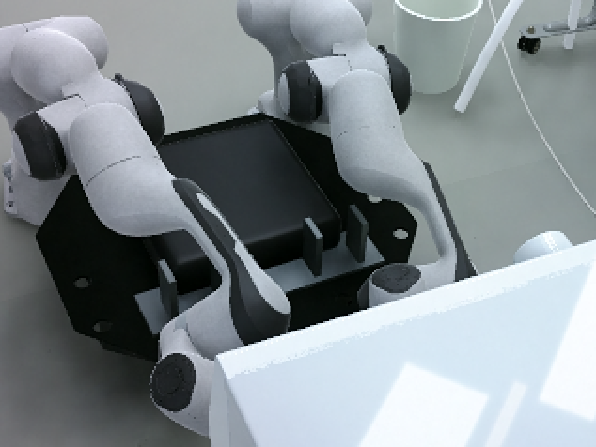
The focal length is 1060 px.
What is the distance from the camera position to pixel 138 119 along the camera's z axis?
1.583m

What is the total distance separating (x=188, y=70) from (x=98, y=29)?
56.6cm

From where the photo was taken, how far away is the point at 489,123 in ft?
7.623

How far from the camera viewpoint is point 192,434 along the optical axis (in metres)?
1.714

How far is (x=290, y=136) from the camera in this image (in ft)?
6.601

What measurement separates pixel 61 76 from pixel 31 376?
51.4 centimetres

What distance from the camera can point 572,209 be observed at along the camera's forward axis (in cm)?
212.5

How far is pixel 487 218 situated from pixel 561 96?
476 millimetres

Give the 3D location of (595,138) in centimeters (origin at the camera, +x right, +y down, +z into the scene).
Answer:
(65.5, -18.9, 229.8)

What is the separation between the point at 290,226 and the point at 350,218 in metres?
0.099

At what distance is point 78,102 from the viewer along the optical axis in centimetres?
157.2

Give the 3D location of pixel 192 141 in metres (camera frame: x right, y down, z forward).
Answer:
(-0.180, -0.141, 1.873)

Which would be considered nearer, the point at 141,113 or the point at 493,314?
the point at 493,314

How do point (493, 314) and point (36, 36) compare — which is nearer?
point (493, 314)

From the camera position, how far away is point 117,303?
1698 millimetres

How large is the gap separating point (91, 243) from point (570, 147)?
1063 millimetres

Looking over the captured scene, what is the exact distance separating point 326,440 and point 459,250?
34.46 inches

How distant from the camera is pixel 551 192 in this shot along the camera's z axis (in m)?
2.161

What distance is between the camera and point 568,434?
2.299 ft

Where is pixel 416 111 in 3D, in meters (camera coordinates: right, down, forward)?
(0.262, -0.248, 2.343)
